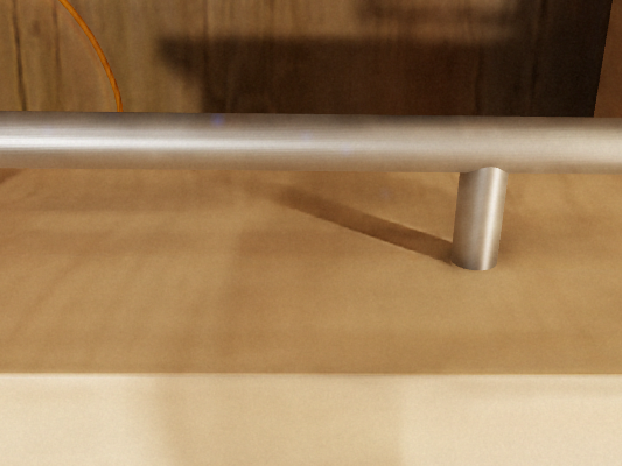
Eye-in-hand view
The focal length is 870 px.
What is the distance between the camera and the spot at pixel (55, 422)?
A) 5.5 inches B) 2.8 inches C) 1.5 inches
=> A)
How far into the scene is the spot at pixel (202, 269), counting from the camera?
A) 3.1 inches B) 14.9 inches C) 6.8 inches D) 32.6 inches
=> C)
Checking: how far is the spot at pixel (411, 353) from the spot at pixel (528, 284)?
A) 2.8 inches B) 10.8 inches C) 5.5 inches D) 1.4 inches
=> D)
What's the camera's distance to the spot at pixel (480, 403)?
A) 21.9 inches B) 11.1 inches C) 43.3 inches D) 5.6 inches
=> D)
